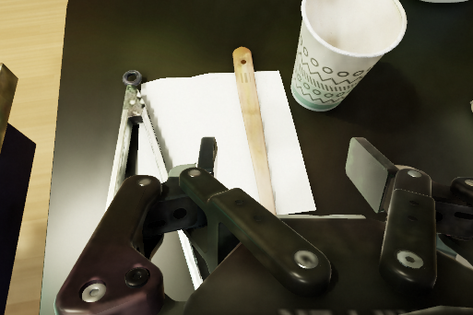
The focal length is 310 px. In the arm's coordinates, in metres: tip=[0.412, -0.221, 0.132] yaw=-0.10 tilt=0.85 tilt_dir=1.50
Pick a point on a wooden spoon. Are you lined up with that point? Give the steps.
Wooden spoon: pixel (245, 55)
Spot straight below the gripper: (257, 203)
Error right in the picture: about -0.007 m
Error up in the picture: about 0.176 m
Picture right, in the arm's axes = (cos(yaw), sin(yaw)) = (cos(-0.10), sin(-0.10)) = (0.995, -0.100)
Picture up, in the arm's axes = (-sin(yaw), cos(yaw)) = (0.100, 0.995)
Move = error right * picture right + error up * picture up = -0.007 * (0.995, -0.100) + 0.176 * (0.100, 0.995) = (0.011, 0.176) m
Goal = tip + move = (0.412, -0.221) + (0.011, 0.176) = (0.423, -0.045) m
Distance to move = sqrt(0.011^2 + 0.176^2) = 0.176 m
Lined up (within 0.02 m)? 0.176 >= 0.02, so no
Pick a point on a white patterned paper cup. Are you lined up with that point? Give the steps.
White patterned paper cup: pixel (333, 25)
Spot straight below the gripper: (257, 203)
Error right in the picture: about 0.081 m
Error up in the picture: about 0.169 m
Picture right, in the arm's axes = (cos(yaw), sin(yaw)) = (cos(-0.10), sin(-0.10)) = (0.995, -0.100)
Picture up, in the arm's axes = (-sin(yaw), cos(yaw)) = (0.100, 0.995)
Move = error right * picture right + error up * picture up = 0.081 * (0.995, -0.100) + 0.169 * (0.100, 0.995) = (0.097, 0.160) m
Goal = tip + move = (0.412, -0.221) + (0.097, 0.160) = (0.509, -0.061) m
Distance to move = sqrt(0.097^2 + 0.160^2) = 0.187 m
Lined up (within 0.02 m)? 0.187 >= 0.02, so no
